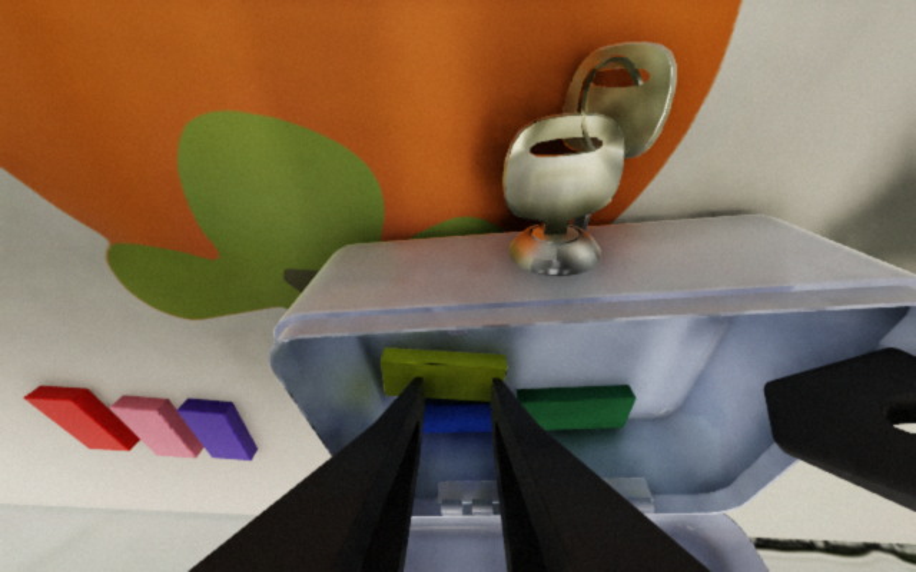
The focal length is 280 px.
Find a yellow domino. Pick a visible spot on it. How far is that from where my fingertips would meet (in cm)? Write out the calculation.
Where the fingertips would meet: at (457, 391), depth ≈ 10.7 cm
Yellow domino: at (397, 371), depth ≈ 10.1 cm
Ahead = object depth - fingertip depth = 10.1 - 10.7 = -0.6 cm
Right of the fingertips ≈ -2.2 cm
Down from the fingertips ≈ -0.9 cm
Total distance = sqrt(ahead^2 + right^2 + down^2) = sqrt((-0.6)^2 + (-2.2)^2 + (-0.9)^2) = 2.5 cm
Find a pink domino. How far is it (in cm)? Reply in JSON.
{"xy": [168, 436], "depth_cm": 14.0}
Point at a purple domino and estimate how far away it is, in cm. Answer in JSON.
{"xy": [218, 423], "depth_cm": 13.3}
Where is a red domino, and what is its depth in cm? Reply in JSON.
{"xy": [78, 411], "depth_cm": 12.8}
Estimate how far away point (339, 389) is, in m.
0.09
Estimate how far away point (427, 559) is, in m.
0.11
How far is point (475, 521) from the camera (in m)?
0.11
